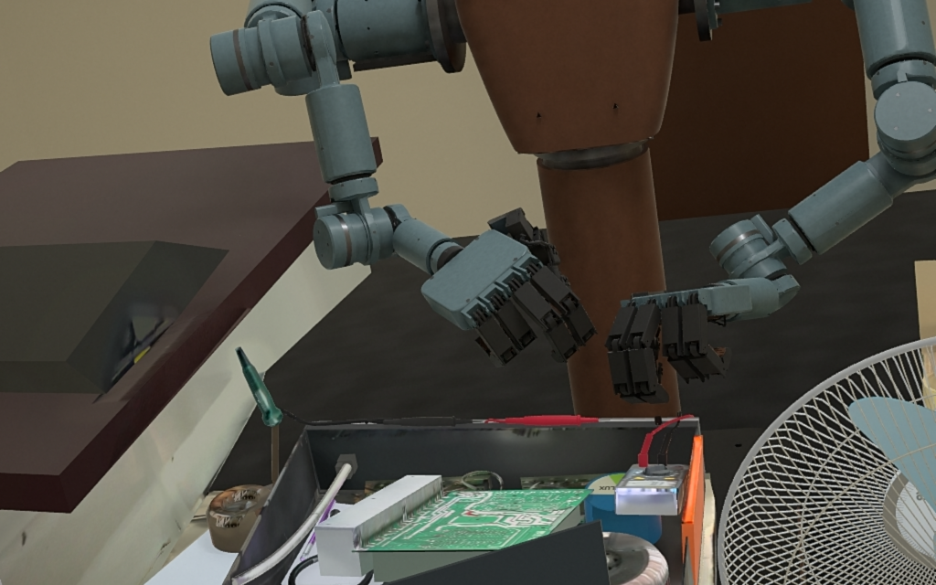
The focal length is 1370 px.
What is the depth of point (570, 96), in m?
1.771
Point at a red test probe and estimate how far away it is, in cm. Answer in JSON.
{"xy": [573, 419], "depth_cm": 153.8}
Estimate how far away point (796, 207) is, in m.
1.650
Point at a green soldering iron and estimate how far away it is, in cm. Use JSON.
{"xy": [257, 391], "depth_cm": 154.9}
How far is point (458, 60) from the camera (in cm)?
186.6
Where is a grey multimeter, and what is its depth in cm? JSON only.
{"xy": [639, 483], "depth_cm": 136.4}
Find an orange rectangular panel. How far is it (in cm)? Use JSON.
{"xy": [696, 502], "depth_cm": 135.9}
